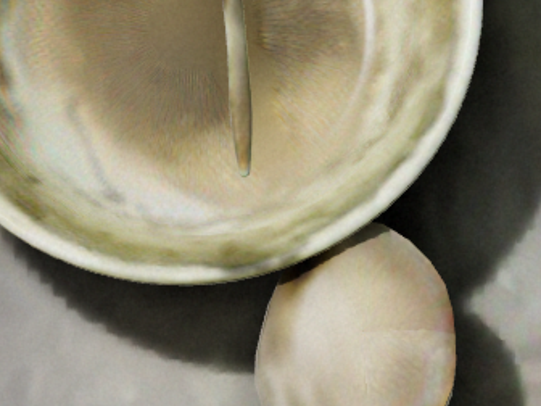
1. Depth to the thin rod at <235, 29>, please. Answer in millimetres. Answer in JSON.
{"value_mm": 545}
2. Tell me the distance between the camera and point <477, 178>. Answer in millimetres. Answer in JSON.
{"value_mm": 556}
3. Estimate the camera's range to point <111, 168>. Answer in millimetres. Answer in JSON.
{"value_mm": 548}
4. At what distance from the camera does point <358, 147> appear, in millimetres? Answer in JSON.
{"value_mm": 546}
5. distance from camera to point <289, 302>, in millimetres? Answer in JSON.
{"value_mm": 532}
6. How long would a straight line from point <477, 178> to point <536, 273> be, in millimetres? Answer in JSON.
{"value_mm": 14}
